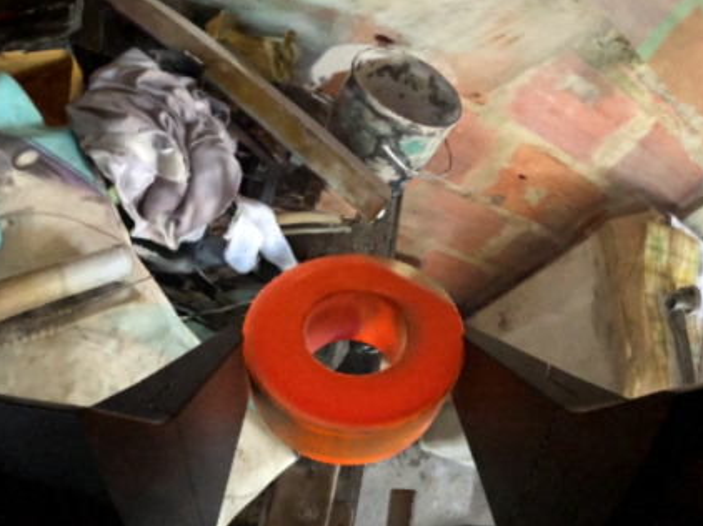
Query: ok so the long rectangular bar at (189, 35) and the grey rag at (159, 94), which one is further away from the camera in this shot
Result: the long rectangular bar
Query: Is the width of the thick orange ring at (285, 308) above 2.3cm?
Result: yes
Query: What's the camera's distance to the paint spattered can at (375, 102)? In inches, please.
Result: about 18.9in
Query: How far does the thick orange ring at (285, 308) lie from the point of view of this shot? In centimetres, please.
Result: about 10.4cm
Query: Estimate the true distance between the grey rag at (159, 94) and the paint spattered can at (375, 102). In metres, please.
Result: about 0.246m
